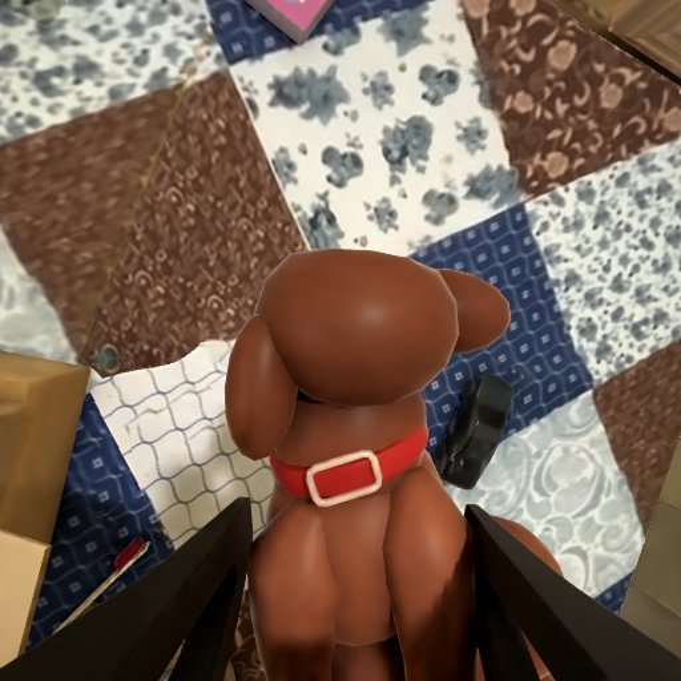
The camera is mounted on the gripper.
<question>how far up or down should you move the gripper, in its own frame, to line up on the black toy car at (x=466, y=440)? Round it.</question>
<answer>Shift 12 centimetres down.</answer>
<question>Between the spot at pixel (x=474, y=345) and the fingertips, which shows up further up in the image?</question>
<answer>In the image, the spot at pixel (x=474, y=345) appears further up.</answer>
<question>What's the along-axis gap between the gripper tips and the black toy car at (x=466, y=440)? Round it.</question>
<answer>Something like 22 centimetres.</answer>
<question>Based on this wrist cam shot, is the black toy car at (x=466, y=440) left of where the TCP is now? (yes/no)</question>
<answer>no</answer>
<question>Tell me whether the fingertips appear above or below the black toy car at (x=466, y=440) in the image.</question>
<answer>In the image, the fingertips are below the black toy car at (x=466, y=440).</answer>
